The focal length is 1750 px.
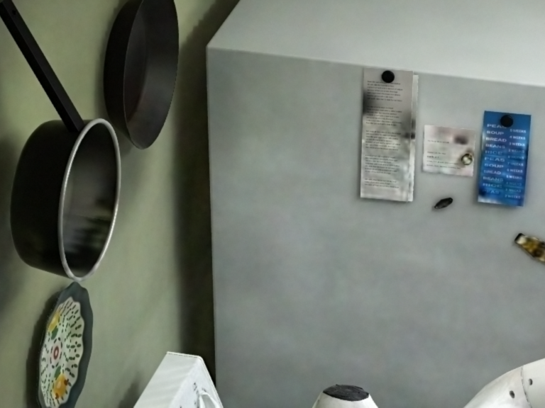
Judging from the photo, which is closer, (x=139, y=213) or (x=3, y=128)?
(x=3, y=128)

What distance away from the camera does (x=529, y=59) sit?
9.711ft

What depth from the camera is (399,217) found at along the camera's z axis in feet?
10.096

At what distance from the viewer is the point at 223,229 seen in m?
3.191

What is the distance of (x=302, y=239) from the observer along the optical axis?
10.351ft

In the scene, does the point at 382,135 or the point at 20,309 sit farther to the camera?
the point at 382,135

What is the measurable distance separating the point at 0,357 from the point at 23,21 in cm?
50.8

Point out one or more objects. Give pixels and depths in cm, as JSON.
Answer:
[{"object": "small note", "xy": [459, 144], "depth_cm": 297.1}, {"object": "blue note", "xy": [507, 149], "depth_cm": 294.7}, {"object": "decorative plate", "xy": [63, 332], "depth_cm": 272.3}, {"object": "saucepan", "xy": [51, 230], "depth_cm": 228.8}, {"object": "white paper note", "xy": [383, 135], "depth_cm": 299.9}]

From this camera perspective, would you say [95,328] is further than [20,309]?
Yes

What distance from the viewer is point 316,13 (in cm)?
312.5

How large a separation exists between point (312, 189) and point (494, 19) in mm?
442

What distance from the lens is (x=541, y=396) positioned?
8.317 ft

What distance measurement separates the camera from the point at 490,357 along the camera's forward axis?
3.172m

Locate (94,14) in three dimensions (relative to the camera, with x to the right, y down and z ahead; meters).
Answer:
(-0.272, -0.289, 2.677)

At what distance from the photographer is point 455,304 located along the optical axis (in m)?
3.136

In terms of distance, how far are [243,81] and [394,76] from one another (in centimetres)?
27.0

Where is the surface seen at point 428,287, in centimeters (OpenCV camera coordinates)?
(27.9, 15.0, 313.4)

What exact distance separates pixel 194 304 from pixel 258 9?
2.081 feet
